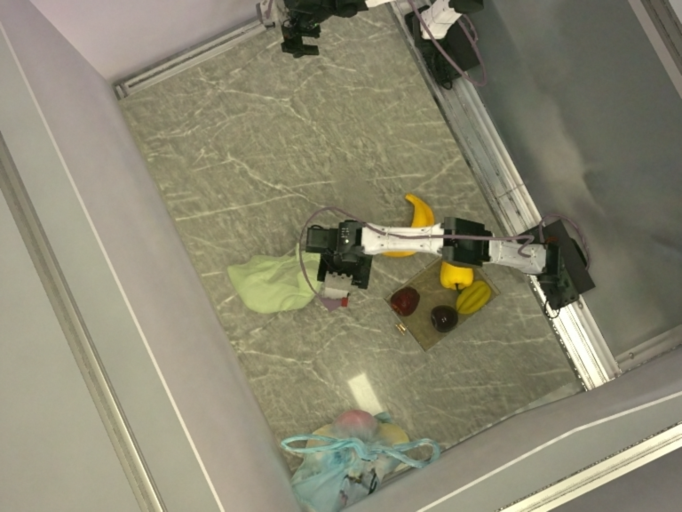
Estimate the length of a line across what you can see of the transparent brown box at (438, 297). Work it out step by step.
Physical span: about 15.6 cm
Edges: (418, 272), (460, 324)
Span in the image = sqrt((460 - 418)^2 + (324 - 272)^2) = 67 px
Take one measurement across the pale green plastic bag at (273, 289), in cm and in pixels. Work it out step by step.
Physical span: about 14.4 cm
Edges: (262, 255), (280, 311)
Span in the image = sqrt((280 - 262)^2 + (311 - 255)^2) = 59 px
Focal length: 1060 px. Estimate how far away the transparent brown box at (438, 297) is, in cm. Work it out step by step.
Depth = focal length * physical span / span in the image = 1060 * 15.6 / 67 = 246.8 cm
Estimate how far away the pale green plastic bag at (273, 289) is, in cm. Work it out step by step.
Depth = focal length * physical span / span in the image = 1060 * 14.4 / 59 = 258.7 cm
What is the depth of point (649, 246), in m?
2.531
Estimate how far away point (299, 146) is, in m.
2.613
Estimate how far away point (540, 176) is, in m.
2.567
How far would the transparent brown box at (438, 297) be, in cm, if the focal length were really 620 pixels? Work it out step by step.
Depth = focal length * physical span / span in the image = 620 * 15.6 / 67 = 144.4 cm
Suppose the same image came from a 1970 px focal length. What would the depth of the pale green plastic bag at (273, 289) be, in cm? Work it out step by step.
Depth = focal length * physical span / span in the image = 1970 * 14.4 / 59 = 480.8 cm
